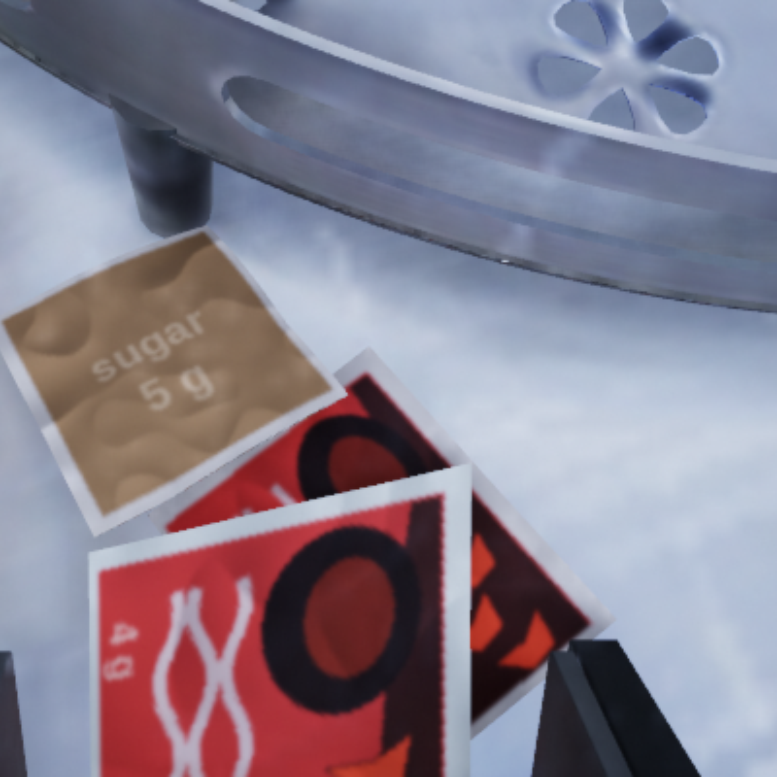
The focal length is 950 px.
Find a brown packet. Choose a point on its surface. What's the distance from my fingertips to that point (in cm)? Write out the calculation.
Where the fingertips would meet: at (279, 723), depth ≈ 13.7 cm
Brown packet: at (115, 397), depth ≈ 15.8 cm
Forward = object depth − fingertip depth = 15.8 − 13.7 = 2.1 cm
Right of the fingertips ≈ -2.7 cm
Down from the fingertips ≈ -4.7 cm
Distance = √(forward² + right² + down²) = √(2.1² + (-2.7)² + (-4.7)²) = 5.8 cm
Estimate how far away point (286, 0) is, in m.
0.148
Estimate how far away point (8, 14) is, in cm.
13.8
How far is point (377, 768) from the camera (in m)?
0.141
